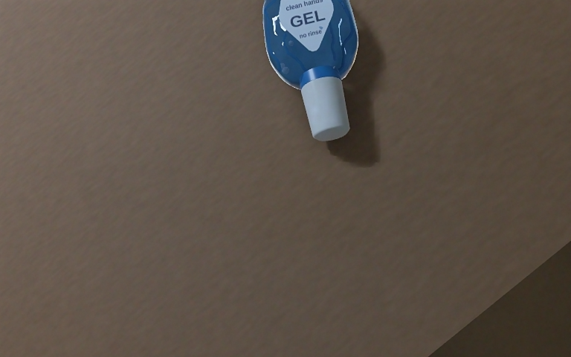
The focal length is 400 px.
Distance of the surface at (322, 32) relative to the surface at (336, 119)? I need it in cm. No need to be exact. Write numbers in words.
Three centimetres
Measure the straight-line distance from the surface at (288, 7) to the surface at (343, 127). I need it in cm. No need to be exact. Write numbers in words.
Four centimetres
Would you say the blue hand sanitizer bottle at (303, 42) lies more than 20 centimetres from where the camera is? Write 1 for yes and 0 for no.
0
